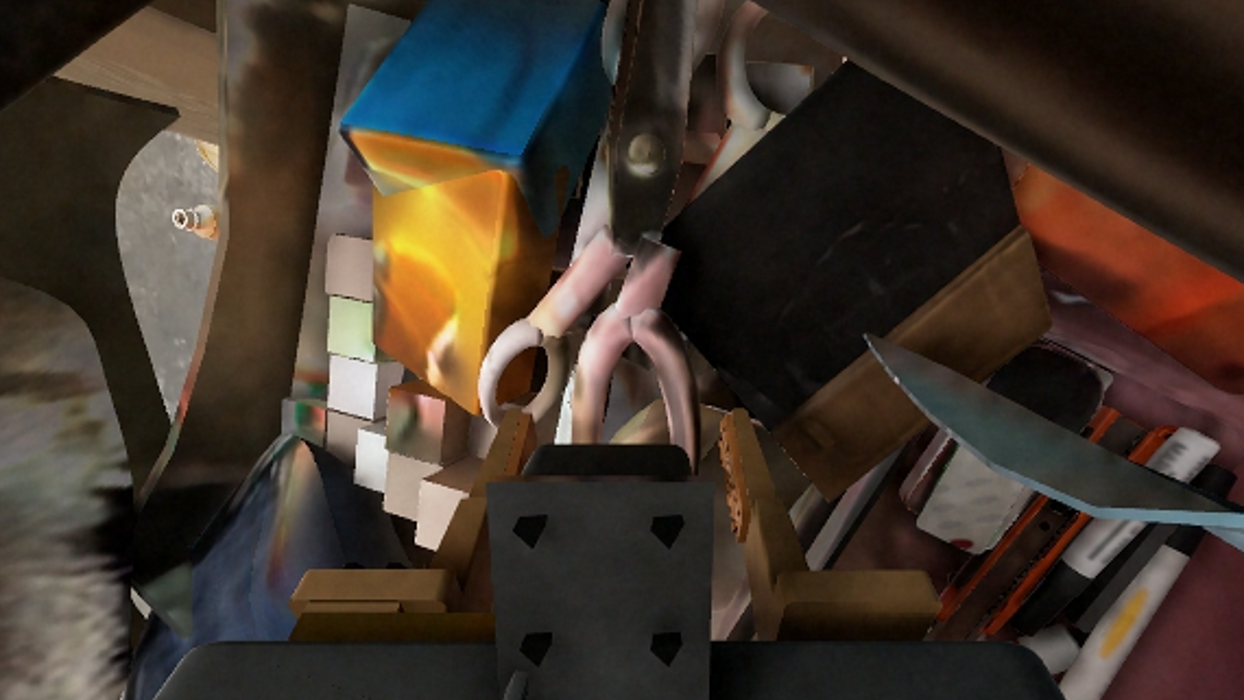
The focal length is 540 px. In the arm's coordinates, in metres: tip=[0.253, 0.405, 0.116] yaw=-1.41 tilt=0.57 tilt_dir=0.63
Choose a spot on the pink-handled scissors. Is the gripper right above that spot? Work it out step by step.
Pink-handled scissors: at (634, 138)
Spot straight below the gripper: (679, 387)
Offset right in the image ≈ 0.003 m
Offset up in the image ≈ 0.080 m
Image right, in the arm's axes = (cos(yaw), sin(yaw)) = (cos(-1.41), sin(-1.41)) = (0.160, -0.987)
Image up, in the arm's axes = (-sin(yaw), cos(yaw)) = (0.987, 0.160)
Move = offset right × image right + offset up × image up = 0.003 × (0.160, -0.987) + 0.080 × (0.987, 0.160) = (0.079, 0.010) m
Goal = tip + move = (0.253, 0.405) + (0.079, 0.010) = (0.332, 0.415) m
Distance to move = √(0.079² + 0.010²) = 0.080 m
Lined up (within 0.02 m)? 0.080 ≥ 0.02, so no
